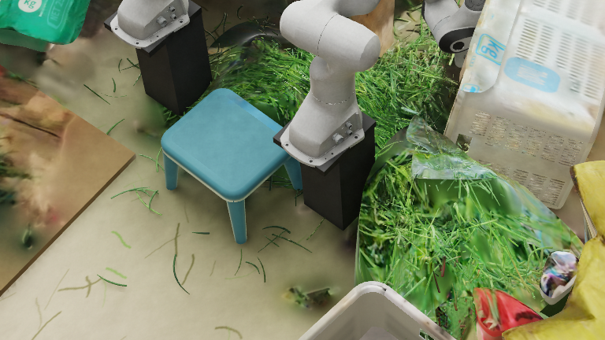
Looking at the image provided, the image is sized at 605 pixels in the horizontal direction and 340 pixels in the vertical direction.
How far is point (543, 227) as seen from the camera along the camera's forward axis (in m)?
3.878

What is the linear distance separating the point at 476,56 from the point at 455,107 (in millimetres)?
140

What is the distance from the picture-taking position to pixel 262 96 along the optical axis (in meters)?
4.233

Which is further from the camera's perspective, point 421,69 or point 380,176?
point 421,69

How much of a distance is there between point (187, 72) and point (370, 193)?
27.86 inches

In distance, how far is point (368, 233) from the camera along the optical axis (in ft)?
12.814

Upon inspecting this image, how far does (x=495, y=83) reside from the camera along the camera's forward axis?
152.75 inches

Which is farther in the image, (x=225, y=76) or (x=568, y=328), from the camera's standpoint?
(x=225, y=76)

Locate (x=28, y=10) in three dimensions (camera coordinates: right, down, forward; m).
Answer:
(-0.766, -0.446, 4.344)

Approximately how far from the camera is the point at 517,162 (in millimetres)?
4030

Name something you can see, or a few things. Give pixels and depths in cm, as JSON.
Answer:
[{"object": "blue plastic stool", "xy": [240, 154], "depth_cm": 408.3}, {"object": "clear plastic bag", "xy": [424, 171], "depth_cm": 384.4}, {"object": "plastic container", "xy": [494, 38], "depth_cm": 393.0}]

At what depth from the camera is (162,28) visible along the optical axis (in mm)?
4133

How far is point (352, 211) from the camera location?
13.649ft

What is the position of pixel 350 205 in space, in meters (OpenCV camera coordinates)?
(0.127, 0.093, 4.124)

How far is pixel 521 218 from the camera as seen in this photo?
3.887m

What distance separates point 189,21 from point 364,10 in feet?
2.119

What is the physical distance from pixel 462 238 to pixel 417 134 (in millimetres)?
320

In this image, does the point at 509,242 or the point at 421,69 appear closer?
the point at 509,242
